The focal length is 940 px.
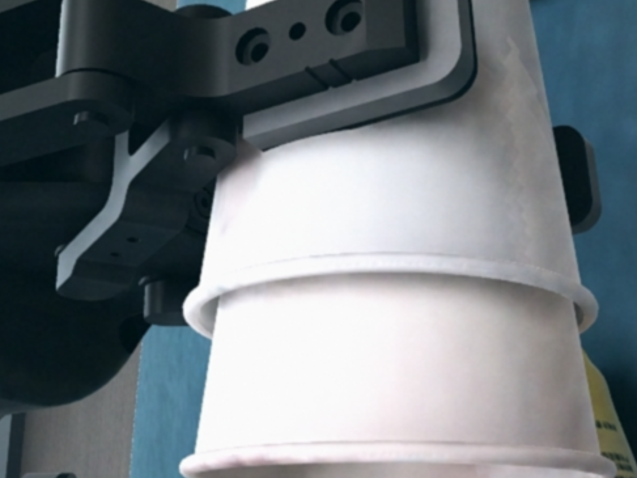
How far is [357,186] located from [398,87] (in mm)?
16

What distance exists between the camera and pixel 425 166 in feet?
0.471

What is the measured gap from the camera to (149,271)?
210 mm

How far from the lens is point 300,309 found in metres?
0.142

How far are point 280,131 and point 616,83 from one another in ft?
0.668

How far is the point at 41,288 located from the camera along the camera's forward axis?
0.214 m

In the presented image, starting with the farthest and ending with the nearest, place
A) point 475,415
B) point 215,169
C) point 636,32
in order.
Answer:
point 636,32 → point 215,169 → point 475,415

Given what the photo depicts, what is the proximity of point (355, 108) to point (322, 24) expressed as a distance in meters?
0.013

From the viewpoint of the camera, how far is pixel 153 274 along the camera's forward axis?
8.34 inches

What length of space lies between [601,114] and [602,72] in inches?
0.58

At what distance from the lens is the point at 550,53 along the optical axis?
0.350 m

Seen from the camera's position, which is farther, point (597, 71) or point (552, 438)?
point (597, 71)

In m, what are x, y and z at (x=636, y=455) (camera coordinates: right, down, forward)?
(0.101, 0.068, 0.296)

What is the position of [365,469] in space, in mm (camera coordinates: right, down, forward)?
(10, 48, 195)

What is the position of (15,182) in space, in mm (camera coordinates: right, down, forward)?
(-57, -11, 178)

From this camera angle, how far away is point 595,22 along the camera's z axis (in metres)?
0.328

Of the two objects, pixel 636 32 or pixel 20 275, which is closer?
pixel 20 275

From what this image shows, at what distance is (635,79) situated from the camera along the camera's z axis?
1.014 ft

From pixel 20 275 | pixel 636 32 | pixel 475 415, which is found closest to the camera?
pixel 475 415

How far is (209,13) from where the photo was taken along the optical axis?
154mm

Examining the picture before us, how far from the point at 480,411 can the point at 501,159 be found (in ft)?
0.135

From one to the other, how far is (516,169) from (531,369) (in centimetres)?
3.2

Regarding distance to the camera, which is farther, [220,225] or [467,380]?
[220,225]
